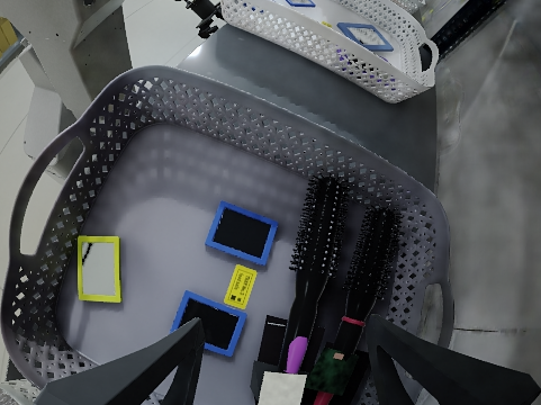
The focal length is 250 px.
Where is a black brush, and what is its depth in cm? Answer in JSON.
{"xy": [334, 363], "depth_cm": 17.6}
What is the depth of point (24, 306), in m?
0.104
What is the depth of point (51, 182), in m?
0.843
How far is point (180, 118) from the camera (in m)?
0.216
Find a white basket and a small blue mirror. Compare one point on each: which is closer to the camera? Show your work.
White basket: at (301, 29), depth ≈ 26.1 cm
Small blue mirror: at (252, 239), depth ≈ 21.2 cm
Comparison: 21.2 < 26.1
Answer: small blue mirror
